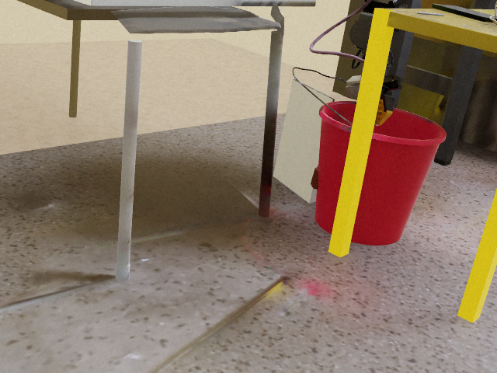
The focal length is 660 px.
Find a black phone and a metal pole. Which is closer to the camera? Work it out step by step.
Black phone: pixel (464, 13), depth ≈ 127.5 cm
Metal pole: pixel (266, 175), depth ≈ 144.7 cm
Comparison: 127.5 < 144.7
Closer: black phone
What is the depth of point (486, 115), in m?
2.26
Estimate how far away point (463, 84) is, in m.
1.93
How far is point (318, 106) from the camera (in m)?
1.55
